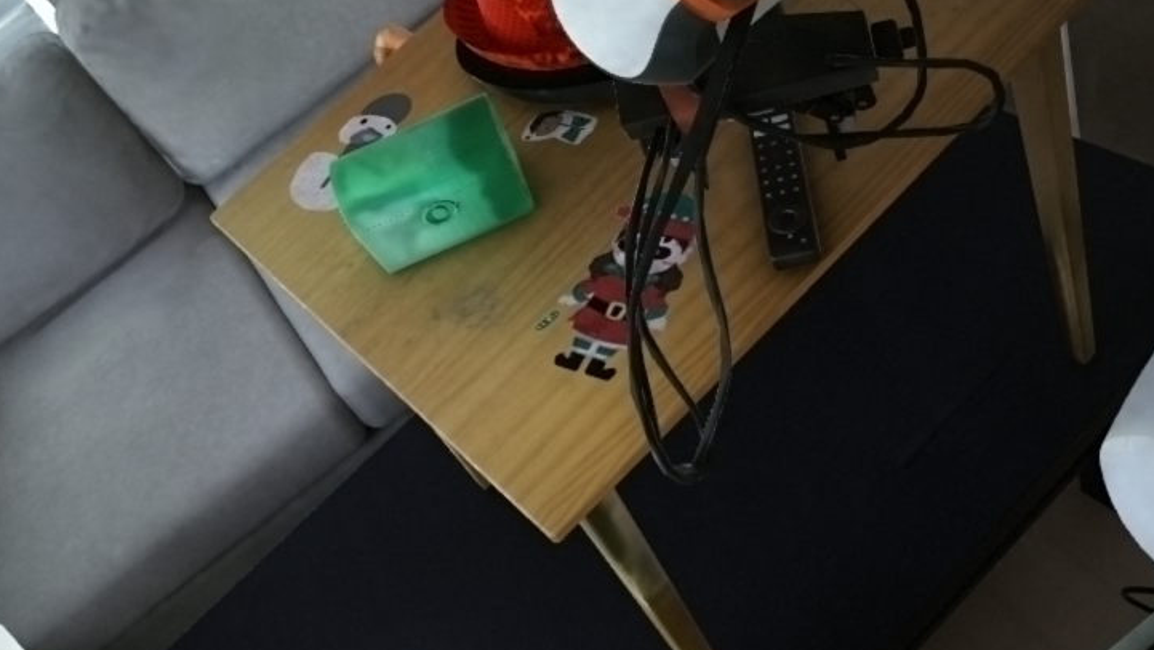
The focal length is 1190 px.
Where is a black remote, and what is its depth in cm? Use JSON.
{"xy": [796, 244], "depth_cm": 78.3}
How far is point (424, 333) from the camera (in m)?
0.90
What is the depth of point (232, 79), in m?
1.97
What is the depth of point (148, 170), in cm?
197.9
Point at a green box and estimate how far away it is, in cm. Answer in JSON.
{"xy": [432, 159], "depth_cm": 89.6}
